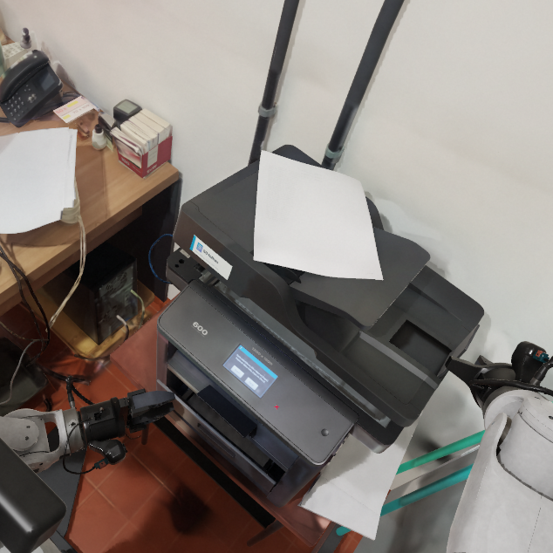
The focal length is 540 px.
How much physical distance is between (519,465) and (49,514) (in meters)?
0.456

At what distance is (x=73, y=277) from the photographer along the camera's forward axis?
172.3 centimetres

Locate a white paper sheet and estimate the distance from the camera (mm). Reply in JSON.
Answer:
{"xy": [39, 182], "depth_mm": 1232}

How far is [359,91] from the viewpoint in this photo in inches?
39.70

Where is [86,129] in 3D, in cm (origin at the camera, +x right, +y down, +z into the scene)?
(-55.7, -43.1, 155.0)

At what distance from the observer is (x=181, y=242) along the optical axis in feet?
2.936

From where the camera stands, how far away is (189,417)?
44.09 inches

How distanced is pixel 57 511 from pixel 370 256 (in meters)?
0.605

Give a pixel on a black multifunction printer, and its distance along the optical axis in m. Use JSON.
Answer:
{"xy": [321, 344], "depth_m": 0.838}

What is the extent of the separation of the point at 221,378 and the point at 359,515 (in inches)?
19.83

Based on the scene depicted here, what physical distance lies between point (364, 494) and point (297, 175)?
2.284 feet

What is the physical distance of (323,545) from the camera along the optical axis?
174.5 centimetres

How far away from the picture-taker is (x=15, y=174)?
1245mm

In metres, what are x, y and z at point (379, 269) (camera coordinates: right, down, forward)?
(0.167, -0.012, 0.878)

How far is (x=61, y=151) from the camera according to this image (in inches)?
51.38

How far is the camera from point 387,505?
59.83 inches

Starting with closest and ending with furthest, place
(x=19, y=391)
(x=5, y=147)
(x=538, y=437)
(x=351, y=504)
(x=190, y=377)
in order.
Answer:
(x=538, y=437), (x=190, y=377), (x=351, y=504), (x=5, y=147), (x=19, y=391)

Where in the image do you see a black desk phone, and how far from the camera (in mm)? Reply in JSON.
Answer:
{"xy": [37, 93], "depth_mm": 1507}

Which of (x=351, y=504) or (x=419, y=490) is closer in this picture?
(x=351, y=504)

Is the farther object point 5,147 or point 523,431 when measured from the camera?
point 5,147
